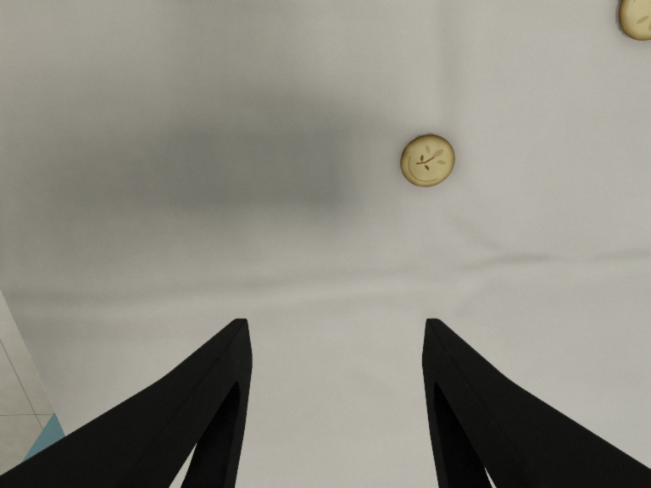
Question: The spot at pixel <214, 346> — depth? Answer in a sentence.
Answer: The spot at pixel <214, 346> has a depth from the camera of 9.4 cm.

Question: Camera distance of the spot at pixel <230, 392>? Answer in a sentence.
Answer: From where the picture was taken, the spot at pixel <230, 392> is about 10.4 cm away.

Question: does the spot at pixel <229, 435> sit closer to the lens than the spot at pixel <108, 432> does
Return a boolean.
Answer: false

Question: I need the actual distance from the spot at pixel <230, 392> to the spot at pixel <473, 418>, not the on-screen one. Answer in a sentence.
Answer: As the crow flies, the spot at pixel <230, 392> to the spot at pixel <473, 418> is 5.3 cm.

Question: At what distance from the camera does the spot at pixel <473, 418> appear? Answer in a sentence.
Answer: The scene depth at the spot at pixel <473, 418> is 7.5 cm.

Question: Measure the straight-line distance from the spot at pixel <108, 432> to the spot at pixel <530, 445>. Answer in a sentence.
Answer: The real-world distance between the spot at pixel <108, 432> and the spot at pixel <530, 445> is approximately 5.5 cm.

